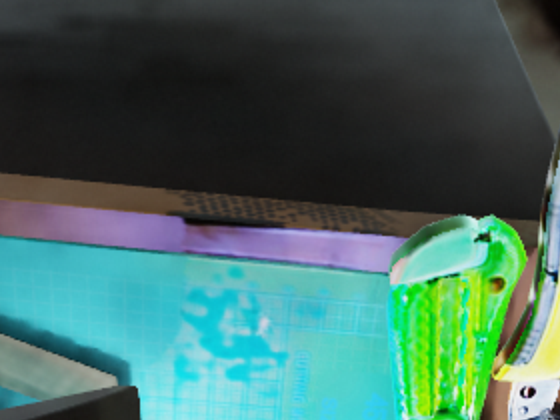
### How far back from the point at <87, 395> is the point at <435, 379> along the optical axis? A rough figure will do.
The point at <435, 379> is 6 inches farther back.

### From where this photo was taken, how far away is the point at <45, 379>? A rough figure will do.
11 inches, roughly.

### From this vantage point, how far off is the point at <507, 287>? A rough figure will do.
I'd estimate 10 inches.

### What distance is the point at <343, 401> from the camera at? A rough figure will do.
Roughly 11 inches from the viewpoint.

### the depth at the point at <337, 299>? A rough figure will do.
11 inches, roughly.

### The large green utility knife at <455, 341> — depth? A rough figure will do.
10 inches from the camera.

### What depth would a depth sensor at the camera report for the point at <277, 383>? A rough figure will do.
11 inches.

